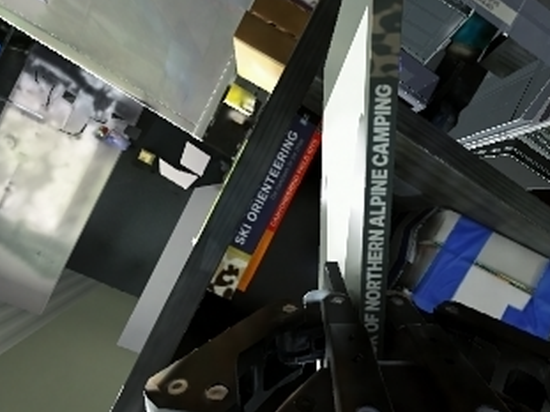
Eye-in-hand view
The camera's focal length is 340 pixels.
Say the depth of the thin gray book near [368, 91]. Give it in millimeters.
Roughly 107mm from the viewpoint.
distance from camera to the point at [464, 294] in millimeters?
430mm, roughly.
Which one's nearer, the point at [407, 112] or the point at [366, 46]?
I'd say the point at [366, 46].
depth check: the point at [409, 313] beyond the point at [294, 124]? (Y/N)
N
Which is farther out, the point at [427, 234] or the point at [430, 404]?
It's the point at [427, 234].
